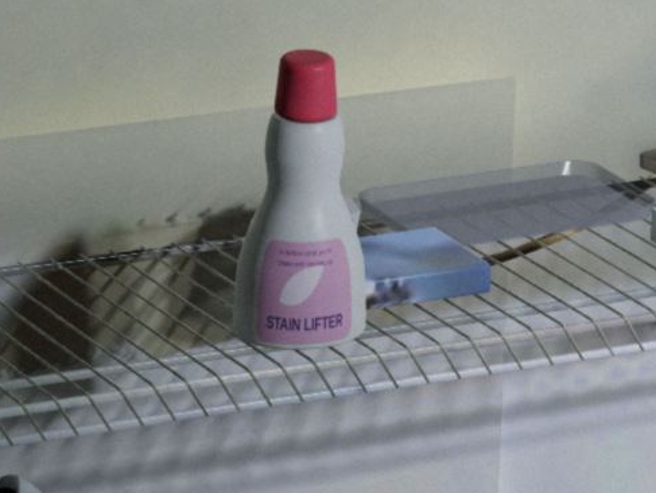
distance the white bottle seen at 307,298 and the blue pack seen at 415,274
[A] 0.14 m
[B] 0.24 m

[A] 0.14 m

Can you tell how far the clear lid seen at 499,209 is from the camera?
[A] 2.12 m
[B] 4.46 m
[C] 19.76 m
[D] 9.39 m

[B] 4.46 m

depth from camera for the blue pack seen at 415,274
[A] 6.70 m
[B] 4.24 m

[B] 4.24 m

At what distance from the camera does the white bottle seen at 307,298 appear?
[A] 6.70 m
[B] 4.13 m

[B] 4.13 m

